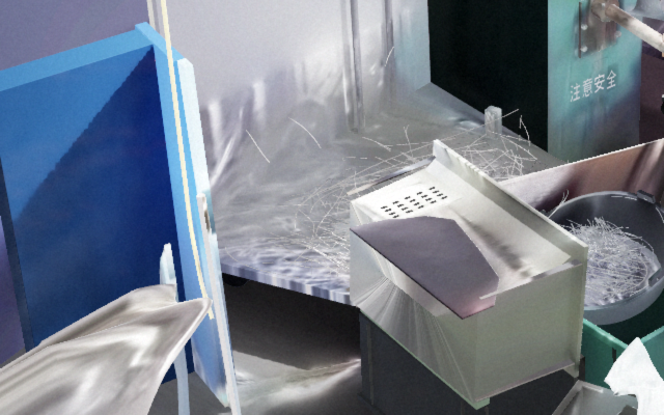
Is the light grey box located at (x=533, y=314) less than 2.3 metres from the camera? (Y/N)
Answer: N
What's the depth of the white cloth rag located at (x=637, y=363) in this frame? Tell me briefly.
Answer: Approximately 4.60 metres.
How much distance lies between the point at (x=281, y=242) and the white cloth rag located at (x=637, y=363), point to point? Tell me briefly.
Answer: Best guess: 1.14 metres.
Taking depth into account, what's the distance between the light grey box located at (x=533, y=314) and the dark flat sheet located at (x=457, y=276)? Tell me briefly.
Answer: Approximately 0.21 metres.
